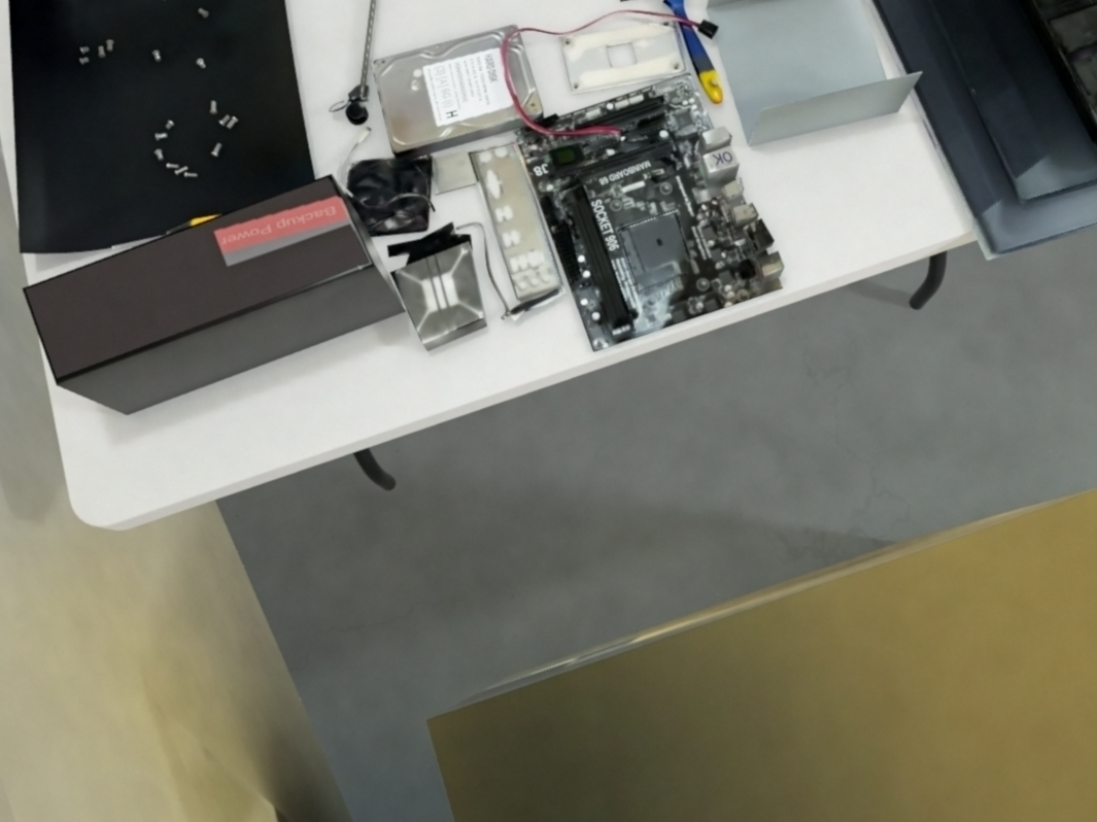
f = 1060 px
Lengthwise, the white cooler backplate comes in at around 114 mm.
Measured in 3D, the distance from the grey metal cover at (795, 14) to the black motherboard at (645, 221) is 258 mm.
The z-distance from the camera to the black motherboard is 964 mm.
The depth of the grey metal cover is 1017 mm.
